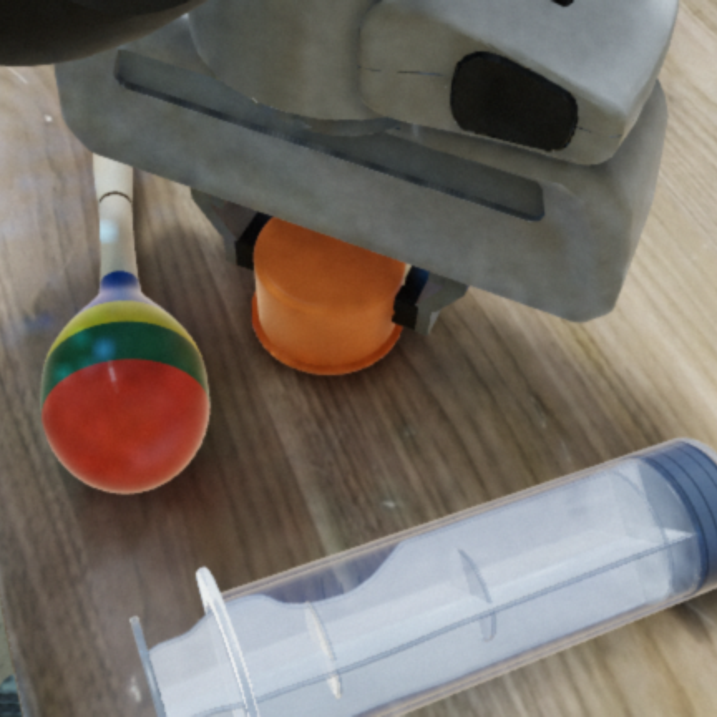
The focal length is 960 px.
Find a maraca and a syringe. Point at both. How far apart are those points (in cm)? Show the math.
Maraca: at (135, 357), depth ≈ 30.7 cm
Syringe: at (648, 535), depth ≈ 27.9 cm
Difference in the image plane ≈ 16.3 cm
Depth difference = 30.7 - 27.9 = 2.8 cm
Total distance = √(difference in the image plane² + depth difference²) = √(16.3² + 2.8²) = 16.5 cm
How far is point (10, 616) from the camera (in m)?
0.32
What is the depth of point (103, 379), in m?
0.30
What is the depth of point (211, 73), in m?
0.29
